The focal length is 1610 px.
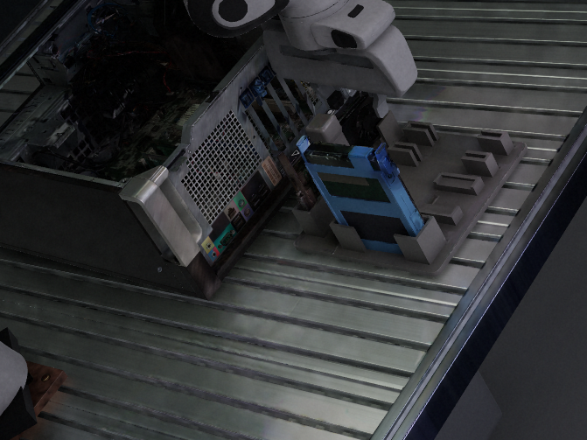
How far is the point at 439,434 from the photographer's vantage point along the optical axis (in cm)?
240.1

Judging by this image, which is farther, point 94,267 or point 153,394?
point 94,267

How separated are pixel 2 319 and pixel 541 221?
73.6 centimetres

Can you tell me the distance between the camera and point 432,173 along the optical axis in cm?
189.3

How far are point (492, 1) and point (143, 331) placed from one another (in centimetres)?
64.4

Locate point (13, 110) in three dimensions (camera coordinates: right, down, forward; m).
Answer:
(-0.434, -0.170, 2.503)

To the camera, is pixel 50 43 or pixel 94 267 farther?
pixel 50 43

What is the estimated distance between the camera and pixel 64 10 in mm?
2248

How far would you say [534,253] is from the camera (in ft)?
5.752

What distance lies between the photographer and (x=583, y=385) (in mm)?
2501

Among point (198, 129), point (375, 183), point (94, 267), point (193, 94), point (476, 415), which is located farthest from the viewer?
point (476, 415)

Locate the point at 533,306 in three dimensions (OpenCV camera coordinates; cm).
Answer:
(39.8, 14.4, 267.5)

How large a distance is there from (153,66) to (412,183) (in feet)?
1.703

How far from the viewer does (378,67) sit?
70.98 inches

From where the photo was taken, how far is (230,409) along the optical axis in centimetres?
176.4

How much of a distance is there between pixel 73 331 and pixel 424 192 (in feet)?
1.586

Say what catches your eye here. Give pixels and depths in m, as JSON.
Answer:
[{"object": "grey parts holder", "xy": [442, 193], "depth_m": 1.858}, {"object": "hard drive", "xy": [352, 176], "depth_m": 1.746}]

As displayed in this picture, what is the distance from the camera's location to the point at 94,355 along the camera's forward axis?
1.943 m
